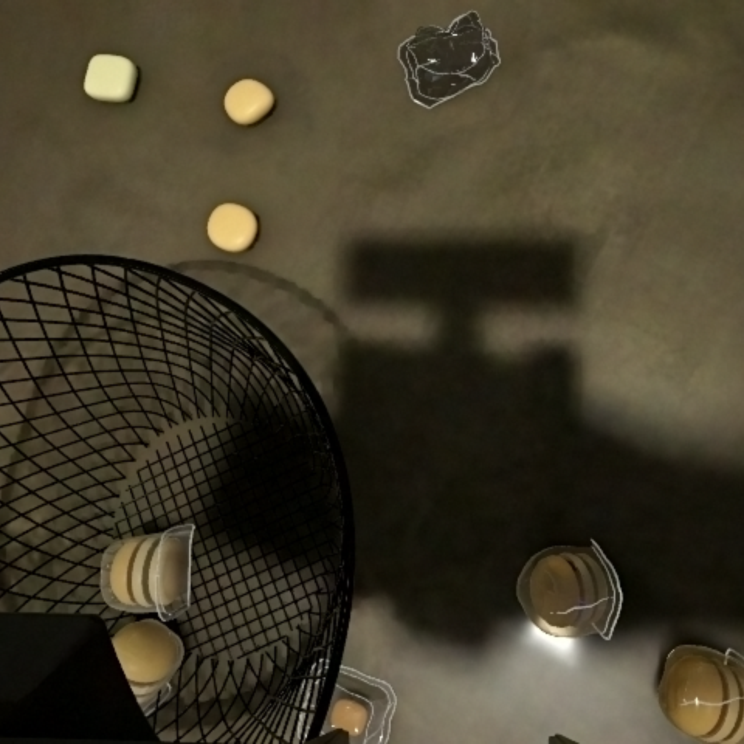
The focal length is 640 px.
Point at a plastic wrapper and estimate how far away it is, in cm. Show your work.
Pixel: (425, 55)
Edges: (406, 77), (491, 35)
Apparent size = sqrt((491 - 406)^2 + (77 - 35)^2) = 95 px
Actual size: about 4.6 cm
Distance = focal length * actual size / apparent size = 640 * 4.6 / 95 = 31.0 cm
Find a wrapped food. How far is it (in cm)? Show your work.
Pixel: (161, 563)
Edges: (100, 568), (190, 573)
Apparent size = sqrt((190 - 100)^2 + (573 - 568)^2) = 90 px
Actual size: about 3.8 cm
Distance = focal length * actual size / apparent size = 640 * 3.8 / 90 = 27.0 cm
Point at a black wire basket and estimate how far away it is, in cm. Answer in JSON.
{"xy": [344, 499], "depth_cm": 18.0}
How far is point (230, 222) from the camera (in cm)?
30.4
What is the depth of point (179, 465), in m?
0.30
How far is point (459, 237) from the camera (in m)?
0.30
